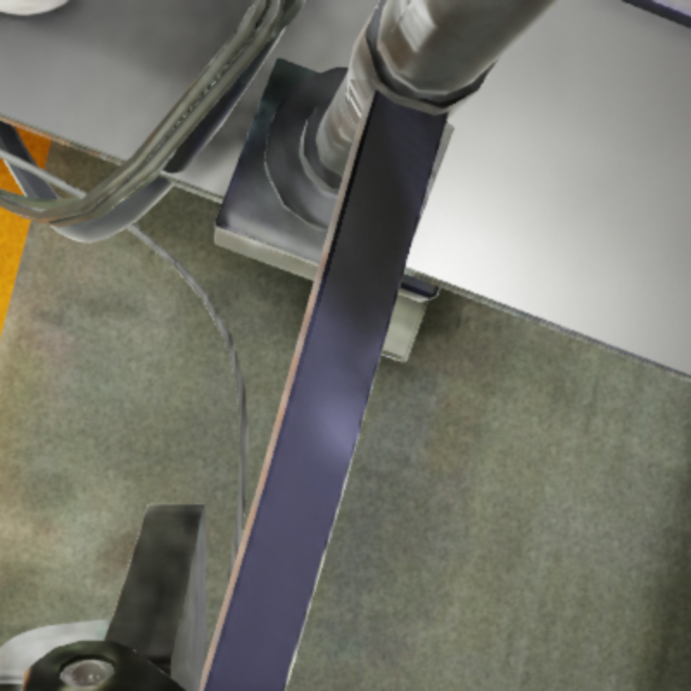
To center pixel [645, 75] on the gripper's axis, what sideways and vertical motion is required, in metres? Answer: 0.117 metres to the right, then 0.029 metres up
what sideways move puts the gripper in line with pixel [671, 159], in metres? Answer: 0.129 metres to the right
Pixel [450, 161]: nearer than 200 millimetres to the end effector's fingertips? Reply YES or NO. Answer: NO
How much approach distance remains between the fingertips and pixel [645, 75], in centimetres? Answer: 37.8 centimetres
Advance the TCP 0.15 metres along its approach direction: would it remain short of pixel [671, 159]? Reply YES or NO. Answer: YES
